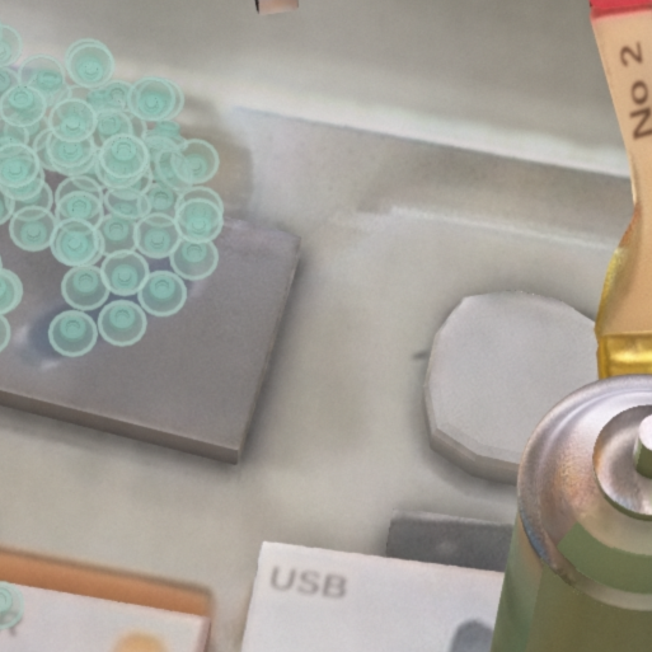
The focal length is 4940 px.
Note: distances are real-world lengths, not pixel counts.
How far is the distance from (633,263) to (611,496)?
22.3cm

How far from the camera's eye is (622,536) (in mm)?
1188

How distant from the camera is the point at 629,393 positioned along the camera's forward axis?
1.21 meters

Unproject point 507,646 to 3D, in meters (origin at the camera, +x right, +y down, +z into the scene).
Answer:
(0.047, 0.083, 1.283)

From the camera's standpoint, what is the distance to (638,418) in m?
1.19

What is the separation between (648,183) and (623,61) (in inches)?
1.51

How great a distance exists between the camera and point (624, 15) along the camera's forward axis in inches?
56.07

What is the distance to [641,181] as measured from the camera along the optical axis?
4.613 feet

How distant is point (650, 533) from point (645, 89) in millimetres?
258

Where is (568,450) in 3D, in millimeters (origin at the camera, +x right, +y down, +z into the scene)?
(59, 30, 1197)

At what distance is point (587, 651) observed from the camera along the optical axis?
4.048 feet

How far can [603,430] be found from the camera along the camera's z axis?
3.902 feet

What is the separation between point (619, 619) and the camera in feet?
3.96

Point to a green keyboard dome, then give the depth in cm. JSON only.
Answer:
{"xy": [116, 272], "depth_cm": 139.4}
